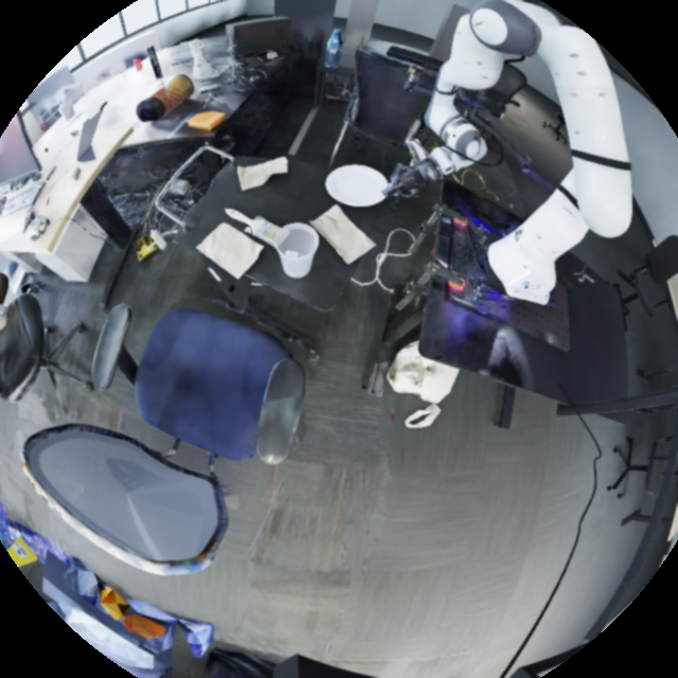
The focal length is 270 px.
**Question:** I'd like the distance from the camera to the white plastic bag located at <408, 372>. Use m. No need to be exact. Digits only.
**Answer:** 1.25

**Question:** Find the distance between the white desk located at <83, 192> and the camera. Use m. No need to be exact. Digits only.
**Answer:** 0.62

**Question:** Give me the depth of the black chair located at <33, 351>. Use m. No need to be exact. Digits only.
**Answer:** 0.64

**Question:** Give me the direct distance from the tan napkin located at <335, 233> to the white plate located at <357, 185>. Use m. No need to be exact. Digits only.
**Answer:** 0.20

